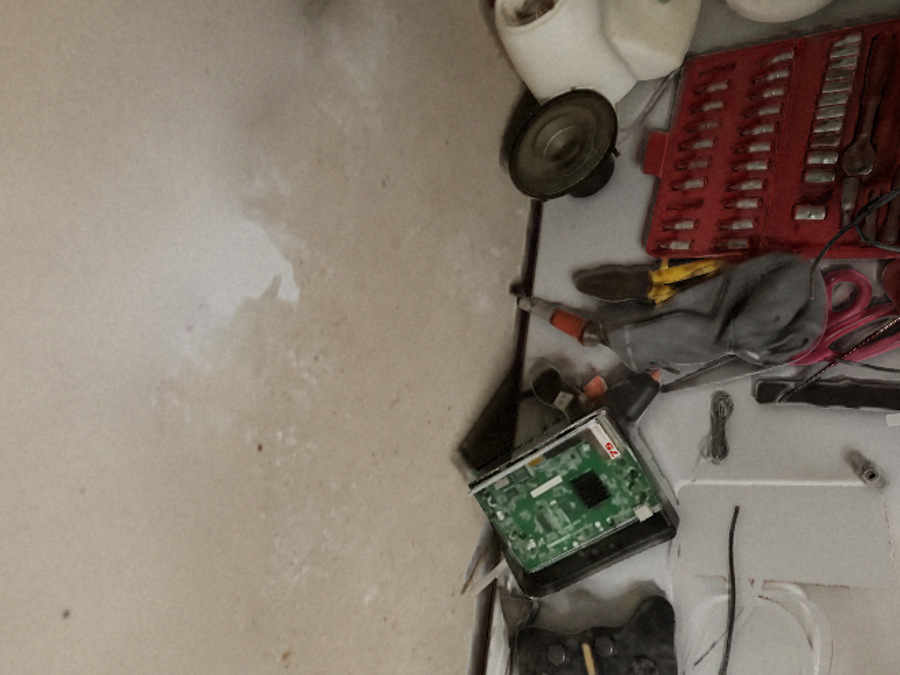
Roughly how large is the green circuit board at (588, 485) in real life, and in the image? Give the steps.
Actual size ≈ 15.5 cm
Edge pixels: (504, 534), (635, 459)
Apparent size = √((635 − 504)² + (534 − 459)²) = 151 px
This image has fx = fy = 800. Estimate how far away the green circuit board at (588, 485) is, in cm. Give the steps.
Depth = focal length × actual size ÷ apparent size = 800 × 15.5 ÷ 151 = 82.1 cm
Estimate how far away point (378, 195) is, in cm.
83.9
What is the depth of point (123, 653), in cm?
58.5
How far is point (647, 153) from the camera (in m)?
0.891
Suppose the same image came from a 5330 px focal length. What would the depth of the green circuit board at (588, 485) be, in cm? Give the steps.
Depth = focal length × actual size ÷ apparent size = 5330 × 15.5 ÷ 151 = 547.1 cm
